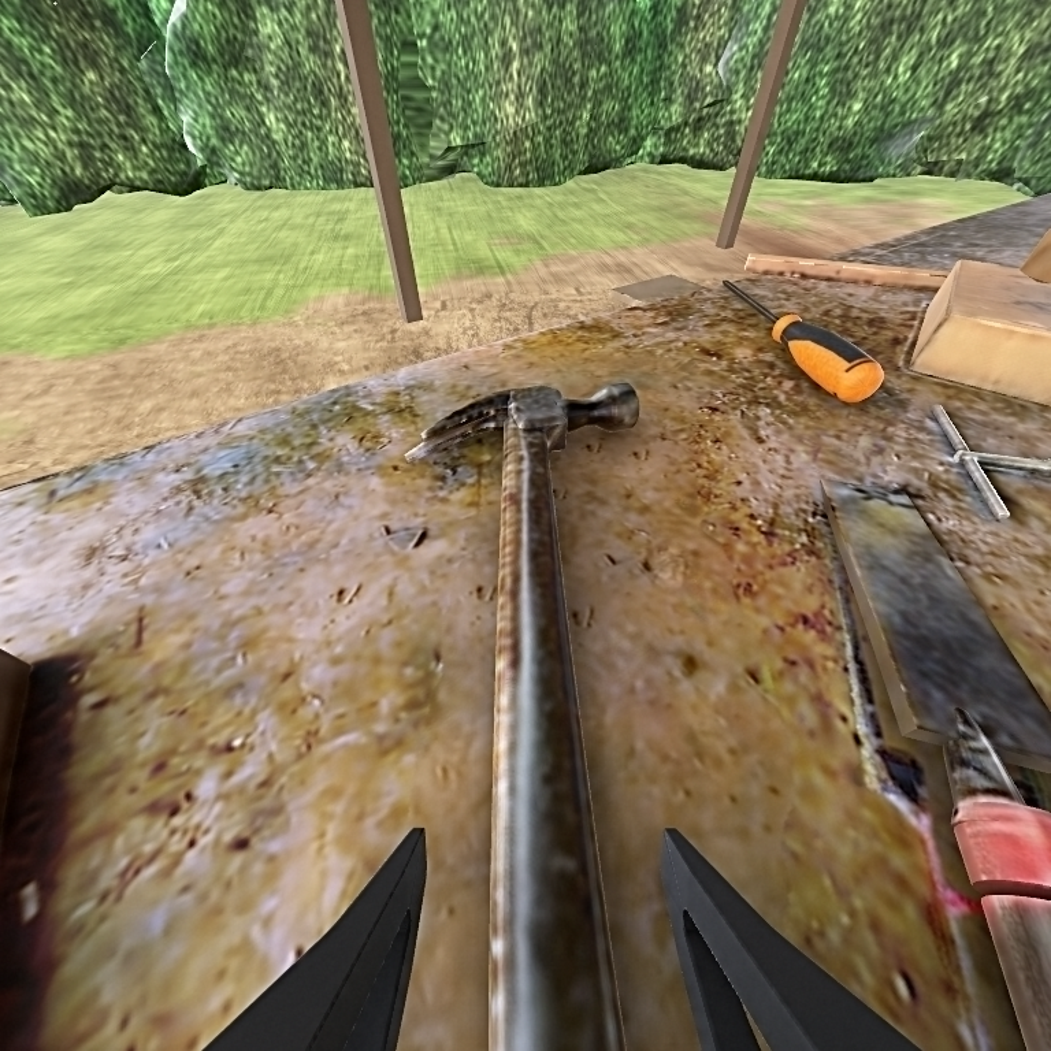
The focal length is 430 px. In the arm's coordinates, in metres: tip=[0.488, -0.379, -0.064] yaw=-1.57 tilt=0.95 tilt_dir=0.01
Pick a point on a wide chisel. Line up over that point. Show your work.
Wide chisel: at (935, 611)
Where the gripper would land: (543, 851)
Offset right in the picture ~ 0.160 m
Offset up in the picture ~ 0.078 m
Picture right, in the arm's axes = (cos(yaw), sin(yaw)) = (cos(-1.57), sin(-1.57)) = (0.001, -1.000)
Picture up, in the arm's axes = (-sin(yaw), cos(yaw)) = (1.000, 0.001)
Move = offset right * picture right + offset up * picture up = 0.160 * (0.001, -1.000) + 0.078 * (1.000, 0.001) = (0.078, -0.160) m
Target = tip + move = (0.488, -0.379) + (0.078, -0.160) = (0.566, -0.539) m
Length of the move = sqrt(0.078**2 + (-0.160)**2) = 0.178 m
Lined up before moving (within 0.02 m)? 0.178 >= 0.02, so no
